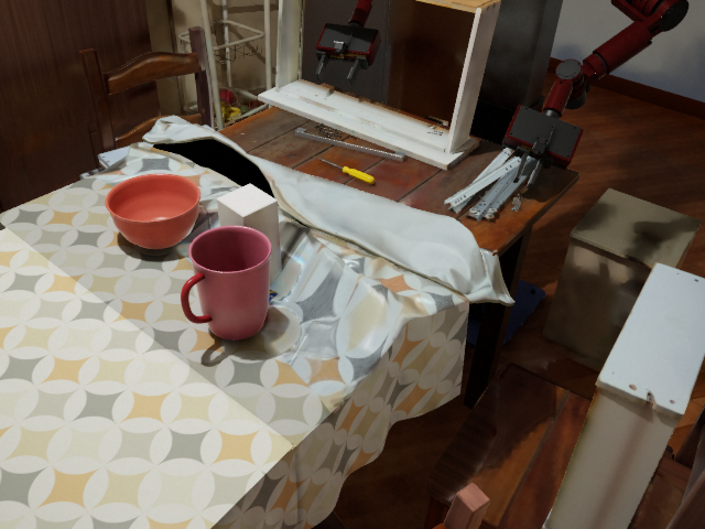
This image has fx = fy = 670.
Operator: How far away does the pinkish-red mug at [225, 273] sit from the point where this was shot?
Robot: The camera is 0.98 metres from the pinkish-red mug at [225, 273].
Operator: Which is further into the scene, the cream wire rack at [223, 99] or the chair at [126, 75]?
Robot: Farther: the cream wire rack
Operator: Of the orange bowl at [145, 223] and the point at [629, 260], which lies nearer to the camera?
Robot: Going with the orange bowl at [145, 223].
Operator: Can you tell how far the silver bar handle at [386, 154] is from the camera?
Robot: Roughly 1.60 metres from the viewpoint.
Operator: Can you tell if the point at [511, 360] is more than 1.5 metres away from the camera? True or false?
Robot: True
